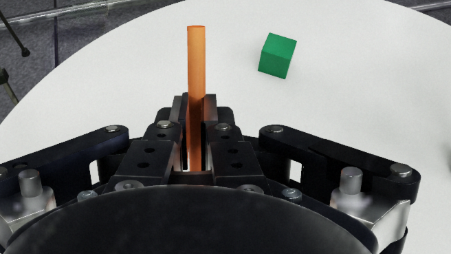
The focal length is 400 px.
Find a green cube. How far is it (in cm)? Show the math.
Location: (271, 54)
Opposite edges: (270, 74), (282, 36)
Apparent size = sqrt((282 - 270)^2 + (74 - 36)^2) = 40 px
Actual size ≈ 6.7 cm
Depth = focal length * actual size / apparent size = 400 * 6.7 / 40 = 67.0 cm
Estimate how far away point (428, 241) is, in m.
0.46
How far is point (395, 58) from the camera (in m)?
0.71
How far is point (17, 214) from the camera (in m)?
0.09
